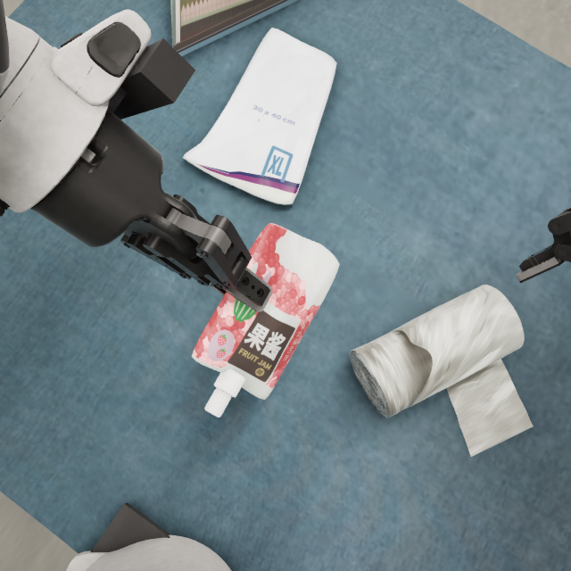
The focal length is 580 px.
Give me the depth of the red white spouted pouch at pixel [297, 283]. around 18.0 in
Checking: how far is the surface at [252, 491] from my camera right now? around 20.7 in
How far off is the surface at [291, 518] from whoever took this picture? around 20.5 in
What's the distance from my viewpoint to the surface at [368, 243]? around 23.3 in
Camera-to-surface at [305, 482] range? around 20.8 in
